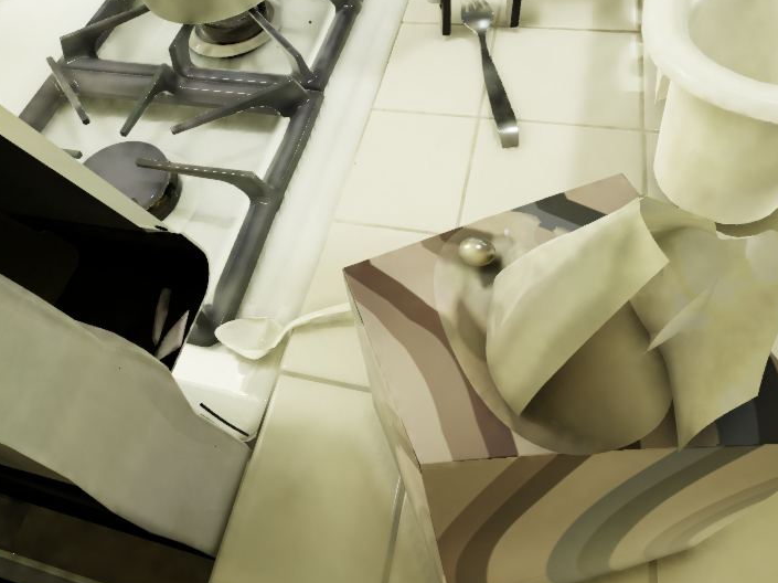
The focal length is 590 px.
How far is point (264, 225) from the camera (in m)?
0.404
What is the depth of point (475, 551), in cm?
20.7
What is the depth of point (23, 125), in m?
0.152
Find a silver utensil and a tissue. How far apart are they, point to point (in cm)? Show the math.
Silver utensil: pixel (479, 18), depth ≈ 47.2 cm
Tissue: pixel (711, 288), depth ≈ 14.2 cm
Gap across the image ≈ 20.2 cm
Depth gap = 47.2 − 14.2 = 33.0 cm
Distance = √(gap across the image² + depth gap²) = √(20.2² + 33.0²) = 38.7 cm
